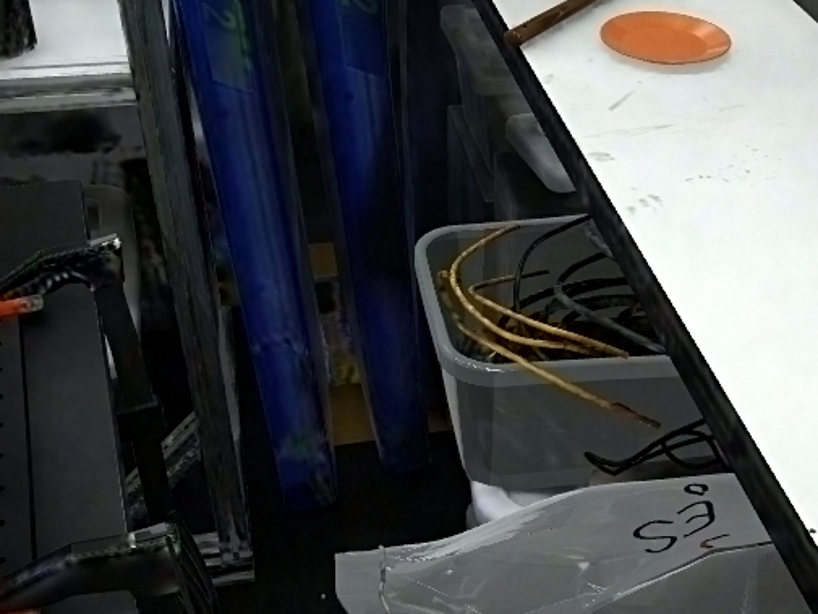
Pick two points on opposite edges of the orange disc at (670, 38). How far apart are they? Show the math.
Physical size ≈ 9.9 cm
Edge pixels: (601, 38), (730, 38)
Size in the image = 730 − 601 = 129 px
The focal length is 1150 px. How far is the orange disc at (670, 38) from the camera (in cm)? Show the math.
Distance from the camera = focal length × physical size ÷ size in the image = 1150 × 9.9 ÷ 129 = 88.3 cm
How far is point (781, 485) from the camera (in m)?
0.495
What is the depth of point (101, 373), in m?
0.666
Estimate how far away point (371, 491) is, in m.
1.735
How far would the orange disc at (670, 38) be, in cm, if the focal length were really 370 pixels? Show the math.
Distance from the camera = focal length × physical size ÷ size in the image = 370 × 9.9 ÷ 129 = 28.4 cm
